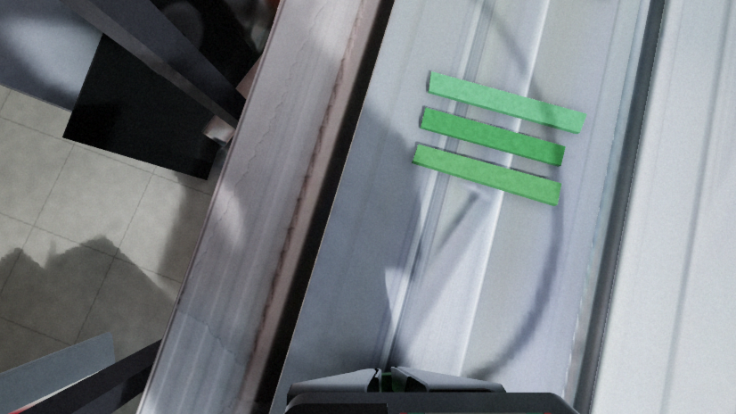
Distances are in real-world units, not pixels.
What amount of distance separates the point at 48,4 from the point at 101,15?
0.534 metres

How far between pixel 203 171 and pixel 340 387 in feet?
3.980

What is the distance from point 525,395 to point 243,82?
116.0 cm

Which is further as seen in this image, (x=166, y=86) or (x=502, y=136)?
(x=166, y=86)

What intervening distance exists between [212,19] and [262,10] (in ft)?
0.874

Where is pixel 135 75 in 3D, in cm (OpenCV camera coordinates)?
(-56.8, -32.9, 75.2)

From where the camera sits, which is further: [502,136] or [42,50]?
[42,50]

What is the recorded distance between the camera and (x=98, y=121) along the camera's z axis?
70.2 cm

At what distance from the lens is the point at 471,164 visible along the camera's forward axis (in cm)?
15.8

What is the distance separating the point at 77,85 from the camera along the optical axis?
703mm

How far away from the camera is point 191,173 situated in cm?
106.5

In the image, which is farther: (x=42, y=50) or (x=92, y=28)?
(x=92, y=28)

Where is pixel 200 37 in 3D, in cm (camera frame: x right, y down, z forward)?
(-50.2, -51.8, 91.1)

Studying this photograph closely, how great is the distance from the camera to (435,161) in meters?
0.158

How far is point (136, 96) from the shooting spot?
0.773m

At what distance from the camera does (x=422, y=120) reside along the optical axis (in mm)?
160

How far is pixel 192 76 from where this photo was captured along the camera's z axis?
0.395m

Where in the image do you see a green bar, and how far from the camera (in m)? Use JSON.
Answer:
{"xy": [429, 124], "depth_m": 0.160}
